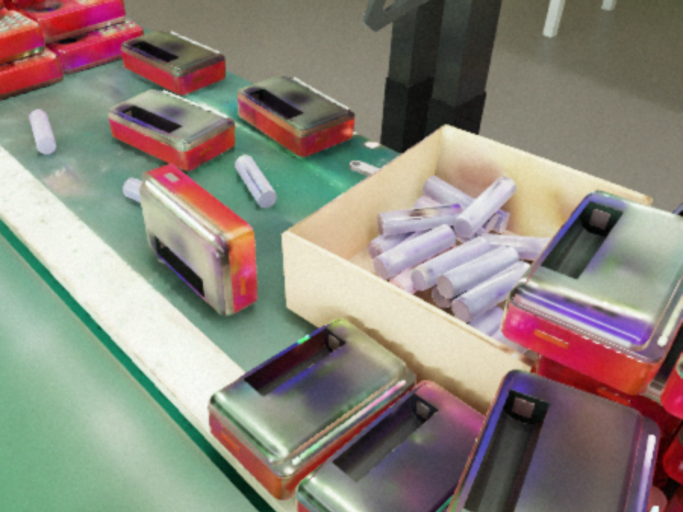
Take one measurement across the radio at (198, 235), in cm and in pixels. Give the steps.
Actual size ≈ 12.1 cm
Endpoints: (142, 183), (257, 291)
Apparent size = √((257 − 142)² + (291 − 183)²) = 158 px
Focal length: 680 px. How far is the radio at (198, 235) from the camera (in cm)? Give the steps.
Distance = focal length × actual size ÷ apparent size = 680 × 12.1 ÷ 158 = 52.1 cm
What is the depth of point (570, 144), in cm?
214.5
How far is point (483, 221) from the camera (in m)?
0.53
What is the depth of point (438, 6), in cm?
105.4
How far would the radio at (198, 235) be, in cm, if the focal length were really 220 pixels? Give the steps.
Distance = focal length × actual size ÷ apparent size = 220 × 12.1 ÷ 158 = 16.8 cm
